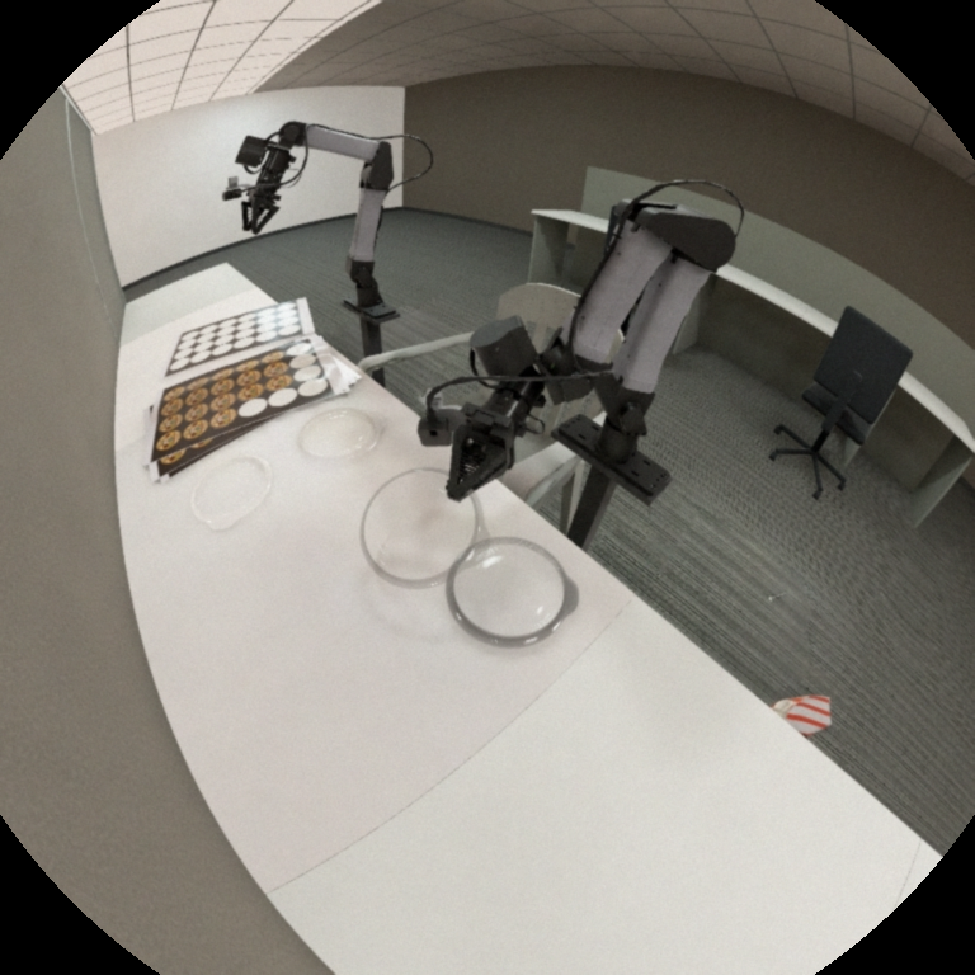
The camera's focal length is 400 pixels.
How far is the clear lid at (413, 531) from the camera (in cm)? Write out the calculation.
Actual span ≈ 15.4 cm
Edge pixels: (364, 556), (479, 499)
Span in the image = sqrt((479 - 364)^2 + (556 - 499)^2) = 128 px
Depth = focal length * actual span / span in the image = 400 * 15.4 / 128 = 48.1 cm
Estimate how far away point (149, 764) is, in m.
0.22
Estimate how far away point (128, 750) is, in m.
0.20
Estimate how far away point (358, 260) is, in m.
0.89
